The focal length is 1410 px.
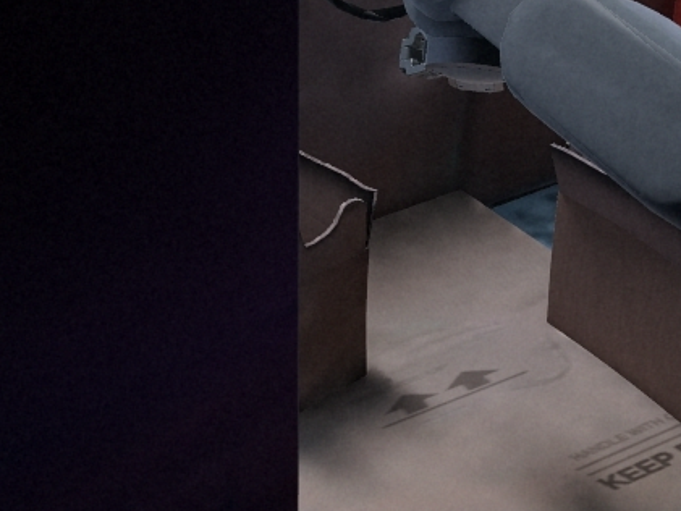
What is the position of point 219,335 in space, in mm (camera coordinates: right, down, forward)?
(-65, 43, 758)

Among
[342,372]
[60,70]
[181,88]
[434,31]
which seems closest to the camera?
[60,70]

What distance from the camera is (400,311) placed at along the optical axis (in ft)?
4.406

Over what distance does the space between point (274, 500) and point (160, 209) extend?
0.766 ft

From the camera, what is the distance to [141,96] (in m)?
0.656

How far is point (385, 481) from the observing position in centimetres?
114.6

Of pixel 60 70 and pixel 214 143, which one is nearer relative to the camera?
pixel 60 70

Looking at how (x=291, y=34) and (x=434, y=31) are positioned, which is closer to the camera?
(x=291, y=34)

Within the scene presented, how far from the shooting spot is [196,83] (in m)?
0.671

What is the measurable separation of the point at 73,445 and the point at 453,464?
49.2 centimetres

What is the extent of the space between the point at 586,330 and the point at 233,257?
620 mm

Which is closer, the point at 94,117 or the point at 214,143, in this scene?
the point at 94,117

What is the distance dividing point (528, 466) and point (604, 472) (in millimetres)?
60

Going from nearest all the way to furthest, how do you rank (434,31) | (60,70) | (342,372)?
(60,70)
(434,31)
(342,372)

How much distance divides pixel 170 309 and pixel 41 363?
0.074 meters

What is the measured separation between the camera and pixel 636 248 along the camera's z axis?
3.930 ft

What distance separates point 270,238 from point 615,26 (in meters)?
0.207

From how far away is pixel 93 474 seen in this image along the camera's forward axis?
75.3 centimetres

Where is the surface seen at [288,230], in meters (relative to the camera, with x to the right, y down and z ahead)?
(-0.028, -0.013, 0.751)

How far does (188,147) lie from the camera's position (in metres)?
0.686

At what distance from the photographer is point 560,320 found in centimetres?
131.5

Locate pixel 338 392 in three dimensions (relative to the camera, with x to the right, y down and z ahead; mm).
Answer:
(-2, 119, 1239)

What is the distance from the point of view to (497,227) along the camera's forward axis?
1473mm
